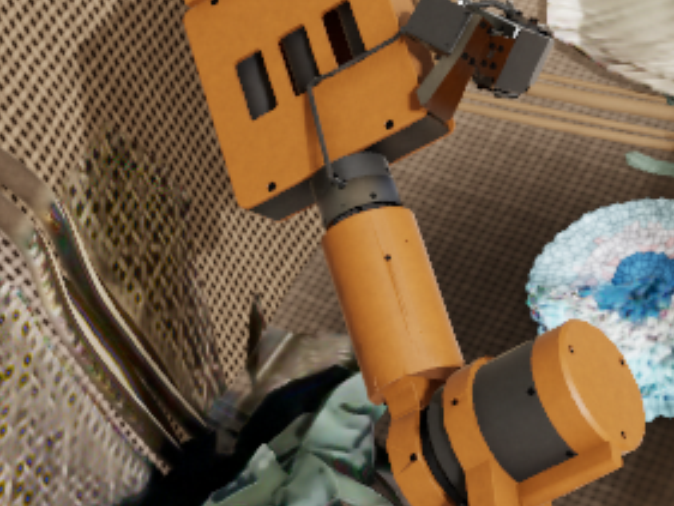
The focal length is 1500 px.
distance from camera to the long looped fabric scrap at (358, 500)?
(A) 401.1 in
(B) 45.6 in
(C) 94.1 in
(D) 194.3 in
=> (B)
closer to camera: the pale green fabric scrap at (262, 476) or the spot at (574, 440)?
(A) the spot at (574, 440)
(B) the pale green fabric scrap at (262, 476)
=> (A)
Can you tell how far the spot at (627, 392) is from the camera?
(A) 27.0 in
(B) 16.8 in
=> (A)
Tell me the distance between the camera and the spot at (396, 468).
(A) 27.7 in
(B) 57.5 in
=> (A)
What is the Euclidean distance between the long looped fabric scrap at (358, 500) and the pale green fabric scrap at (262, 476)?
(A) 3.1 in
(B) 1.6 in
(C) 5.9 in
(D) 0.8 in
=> (A)
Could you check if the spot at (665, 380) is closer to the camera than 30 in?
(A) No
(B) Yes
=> (A)
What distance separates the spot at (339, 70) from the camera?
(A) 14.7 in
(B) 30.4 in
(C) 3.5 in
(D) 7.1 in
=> (B)
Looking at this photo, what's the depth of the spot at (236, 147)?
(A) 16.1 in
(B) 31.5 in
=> (B)
